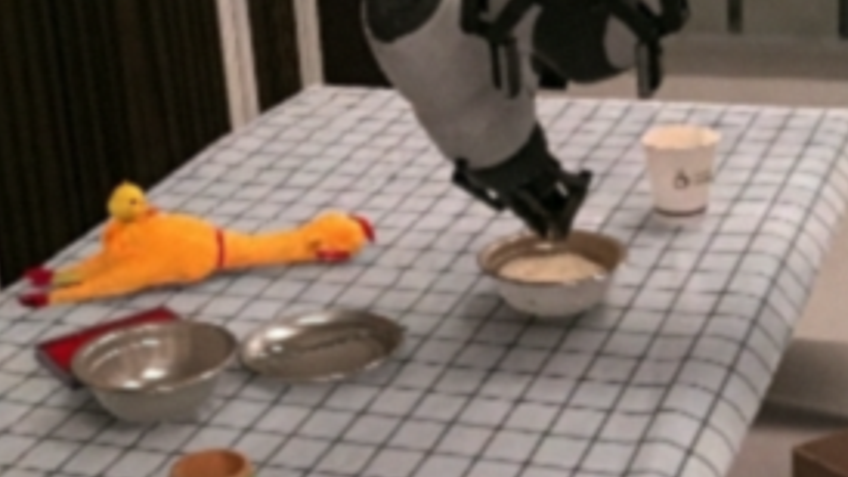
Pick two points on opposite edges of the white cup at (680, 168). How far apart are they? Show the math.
Real span ≈ 10.6 cm
Opposite edges: (680, 123), (680, 226)
Apparent span = 226 - 123 = 103 px
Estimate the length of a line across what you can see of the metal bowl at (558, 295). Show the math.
Real span ≈ 11.2 cm
Opposite edges: (485, 272), (615, 272)
Apparent span = 615 - 485 = 130 px
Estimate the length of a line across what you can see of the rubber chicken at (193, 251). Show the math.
Real span ≈ 5.8 cm
Opposite edges: (188, 217), (198, 278)
Apparent span = √((198 - 188)² + (278 - 217)²) = 62 px
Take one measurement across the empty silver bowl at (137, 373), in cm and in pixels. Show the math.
Real span ≈ 12.3 cm
Opposite edges: (68, 370), (222, 370)
Apparent span = 222 - 68 = 154 px
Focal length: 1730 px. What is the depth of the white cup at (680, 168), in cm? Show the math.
Depth = focal length · real span / apparent span = 1730 · 10.6 / 103 = 178.0 cm
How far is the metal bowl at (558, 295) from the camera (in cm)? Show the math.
Depth = focal length · real span / apparent span = 1730 · 11.2 / 130 = 149.0 cm
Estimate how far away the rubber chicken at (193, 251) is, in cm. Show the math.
Depth = focal length · real span / apparent span = 1730 · 5.8 / 62 = 161.8 cm
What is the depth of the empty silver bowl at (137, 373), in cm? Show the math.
Depth = focal length · real span / apparent span = 1730 · 12.3 / 154 = 138.2 cm
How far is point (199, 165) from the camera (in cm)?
194.6
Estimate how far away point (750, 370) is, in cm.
141.7
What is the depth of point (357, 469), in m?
1.27
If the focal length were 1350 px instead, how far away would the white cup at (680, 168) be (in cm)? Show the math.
Depth = focal length · real span / apparent span = 1350 · 10.6 / 103 = 138.9 cm
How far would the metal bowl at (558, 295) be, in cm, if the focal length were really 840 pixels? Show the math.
Depth = focal length · real span / apparent span = 840 · 11.2 / 130 = 72.4 cm
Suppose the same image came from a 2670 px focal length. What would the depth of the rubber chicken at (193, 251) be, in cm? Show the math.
Depth = focal length · real span / apparent span = 2670 · 5.8 / 62 = 249.8 cm
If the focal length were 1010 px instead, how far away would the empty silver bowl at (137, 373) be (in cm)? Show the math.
Depth = focal length · real span / apparent span = 1010 · 12.3 / 154 = 80.7 cm
